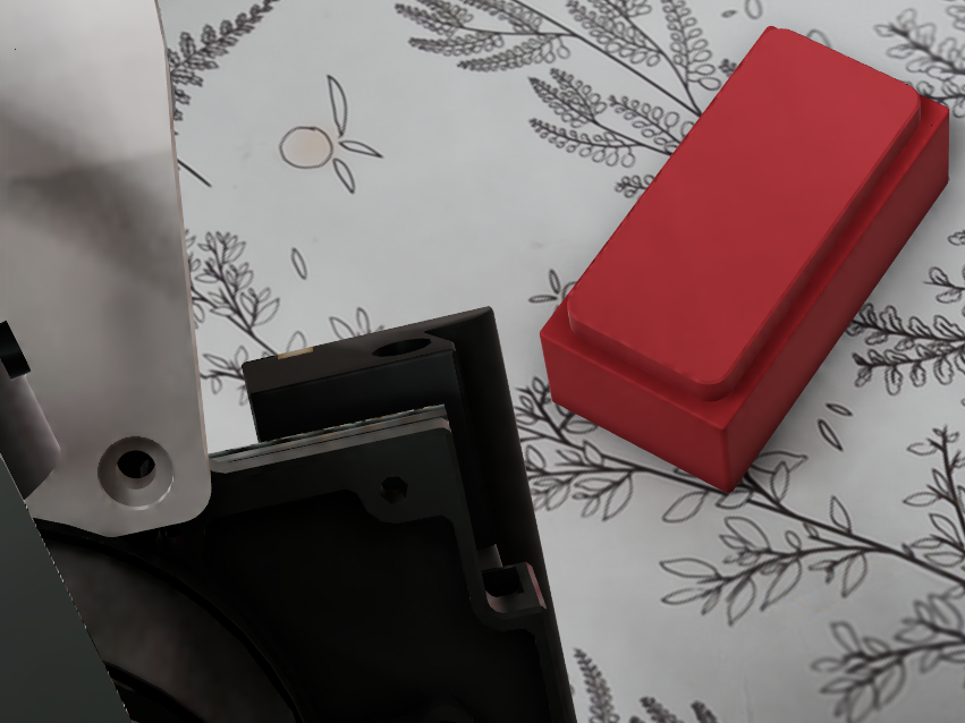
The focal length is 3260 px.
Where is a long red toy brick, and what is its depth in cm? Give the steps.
Pixel: (735, 326)
Endpoints: (619, 436), (875, 69)
Size in pixels = √((875 - 619)² + (436 - 69)²) = 447 px
Physical size ≈ 6.6 cm
Distance from the camera = focal length × physical size / size in pixels = 3260 × 6.6 / 447 = 48.1 cm
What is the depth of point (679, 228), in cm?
46.9
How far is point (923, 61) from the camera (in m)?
0.51
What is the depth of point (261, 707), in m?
0.27
